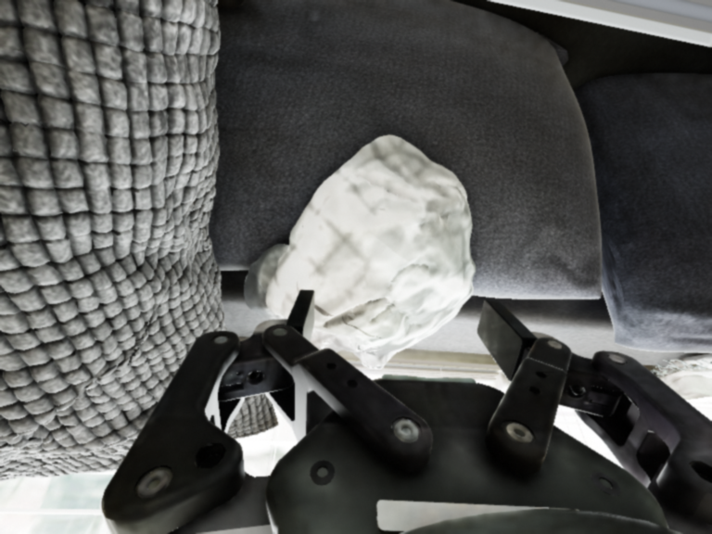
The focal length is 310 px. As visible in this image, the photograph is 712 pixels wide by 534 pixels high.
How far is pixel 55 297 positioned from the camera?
0.150 m

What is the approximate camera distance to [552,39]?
441 millimetres

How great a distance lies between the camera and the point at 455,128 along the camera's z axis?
0.998 ft

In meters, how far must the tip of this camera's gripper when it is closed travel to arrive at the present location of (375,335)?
0.135

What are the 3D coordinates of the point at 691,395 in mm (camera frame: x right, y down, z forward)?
(562, 215, 512)

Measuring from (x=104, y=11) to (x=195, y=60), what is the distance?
0.163ft

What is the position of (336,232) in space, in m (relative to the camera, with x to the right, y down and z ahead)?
(-0.015, -0.027, 0.238)

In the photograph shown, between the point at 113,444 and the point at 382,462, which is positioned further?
the point at 113,444

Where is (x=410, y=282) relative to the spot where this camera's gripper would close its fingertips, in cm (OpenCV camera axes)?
(2.7, -0.4, 10.1)

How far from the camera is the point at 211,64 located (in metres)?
0.192

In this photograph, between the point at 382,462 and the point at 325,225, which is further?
the point at 325,225

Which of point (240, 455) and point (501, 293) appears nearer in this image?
point (240, 455)

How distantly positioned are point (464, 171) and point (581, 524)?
30.4 cm

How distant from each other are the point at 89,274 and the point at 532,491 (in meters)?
0.206

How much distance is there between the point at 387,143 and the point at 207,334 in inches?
8.60

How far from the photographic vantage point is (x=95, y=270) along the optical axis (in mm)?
161

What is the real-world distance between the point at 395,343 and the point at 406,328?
0.026 m

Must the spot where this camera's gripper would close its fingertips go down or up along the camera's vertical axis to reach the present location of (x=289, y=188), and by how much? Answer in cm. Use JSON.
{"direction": "up", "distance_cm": 9.2}

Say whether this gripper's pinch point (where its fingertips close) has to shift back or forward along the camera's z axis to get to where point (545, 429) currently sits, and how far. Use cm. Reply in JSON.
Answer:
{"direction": "back", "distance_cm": 9.9}

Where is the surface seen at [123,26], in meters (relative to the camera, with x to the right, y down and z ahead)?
(-0.102, -0.105, 0.134)

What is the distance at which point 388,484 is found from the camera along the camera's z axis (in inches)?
2.44

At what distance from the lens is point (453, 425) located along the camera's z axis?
0.077m

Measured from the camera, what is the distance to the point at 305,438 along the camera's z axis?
0.235ft

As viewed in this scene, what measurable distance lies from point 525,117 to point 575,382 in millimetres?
311

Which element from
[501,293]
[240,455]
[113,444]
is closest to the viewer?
[240,455]

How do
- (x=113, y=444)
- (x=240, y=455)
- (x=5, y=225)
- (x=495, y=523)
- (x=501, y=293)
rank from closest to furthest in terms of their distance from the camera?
(x=495, y=523)
(x=240, y=455)
(x=5, y=225)
(x=113, y=444)
(x=501, y=293)

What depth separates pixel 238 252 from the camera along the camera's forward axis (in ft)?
1.033
